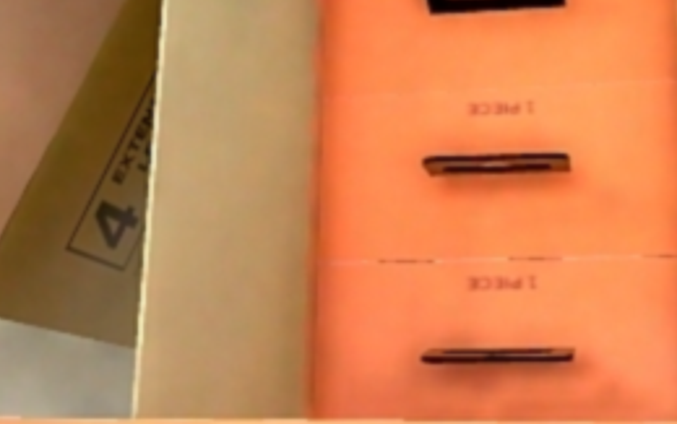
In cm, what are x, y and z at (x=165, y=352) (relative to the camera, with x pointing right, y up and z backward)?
(-4.1, -3.4, -27.3)

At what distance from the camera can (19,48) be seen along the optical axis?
33.0 cm

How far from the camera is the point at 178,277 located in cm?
28.0

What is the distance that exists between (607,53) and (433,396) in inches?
4.46

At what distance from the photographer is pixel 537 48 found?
32.8 centimetres

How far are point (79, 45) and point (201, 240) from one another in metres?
0.091

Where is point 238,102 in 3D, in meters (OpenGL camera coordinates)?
(-0.026, 0.030, -0.304)

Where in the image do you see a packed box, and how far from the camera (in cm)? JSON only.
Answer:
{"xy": [456, 165], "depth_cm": 31.1}

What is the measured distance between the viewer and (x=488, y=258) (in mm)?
318

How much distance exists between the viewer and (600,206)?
12.34 inches

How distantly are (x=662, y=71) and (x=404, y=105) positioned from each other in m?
0.078

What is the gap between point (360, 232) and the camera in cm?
32.9

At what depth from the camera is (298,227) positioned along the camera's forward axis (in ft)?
1.042

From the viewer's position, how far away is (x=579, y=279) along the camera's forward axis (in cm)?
31.0
